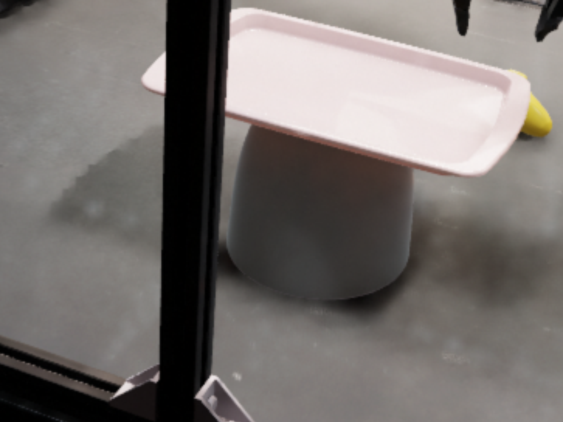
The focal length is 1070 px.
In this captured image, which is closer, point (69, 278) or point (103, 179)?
point (69, 278)

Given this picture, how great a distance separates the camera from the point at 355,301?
2.209 ft

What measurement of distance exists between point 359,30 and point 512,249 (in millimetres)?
373

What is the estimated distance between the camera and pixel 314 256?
25.79 inches

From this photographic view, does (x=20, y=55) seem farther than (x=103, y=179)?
Yes

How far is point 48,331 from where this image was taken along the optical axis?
0.63m

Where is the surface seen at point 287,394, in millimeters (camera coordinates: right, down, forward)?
(4, 102, 598)

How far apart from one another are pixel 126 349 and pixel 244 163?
0.14 metres

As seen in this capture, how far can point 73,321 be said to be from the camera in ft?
2.10

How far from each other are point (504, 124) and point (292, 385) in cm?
19.8

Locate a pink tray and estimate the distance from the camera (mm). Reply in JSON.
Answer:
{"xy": [357, 86], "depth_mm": 678}

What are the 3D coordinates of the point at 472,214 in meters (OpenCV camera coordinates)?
(0.139, 0.003, 0.769)

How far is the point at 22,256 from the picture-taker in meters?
0.69

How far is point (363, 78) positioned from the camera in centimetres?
68.8

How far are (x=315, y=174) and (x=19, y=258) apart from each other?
0.20 m

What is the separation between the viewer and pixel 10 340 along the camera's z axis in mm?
593

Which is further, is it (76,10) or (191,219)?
(76,10)

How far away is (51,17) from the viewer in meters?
1.00
